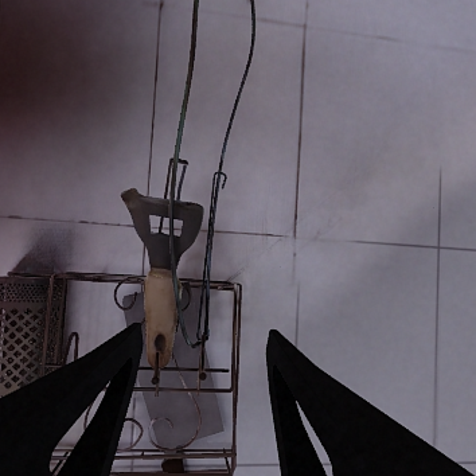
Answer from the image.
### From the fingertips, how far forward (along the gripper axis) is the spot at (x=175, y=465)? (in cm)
7.0 cm or so.

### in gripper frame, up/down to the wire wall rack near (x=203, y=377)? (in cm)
Just 9.0 cm down.

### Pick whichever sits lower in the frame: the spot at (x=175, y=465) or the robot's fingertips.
In the frame, the spot at (x=175, y=465) appears lower than the robot's fingertips.

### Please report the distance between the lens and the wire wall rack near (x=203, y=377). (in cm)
20.5 cm from the camera.

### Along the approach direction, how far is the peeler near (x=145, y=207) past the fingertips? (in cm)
10.5 cm ahead.

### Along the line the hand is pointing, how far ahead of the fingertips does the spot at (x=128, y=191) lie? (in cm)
The spot at (x=128, y=191) is 10.8 cm ahead.

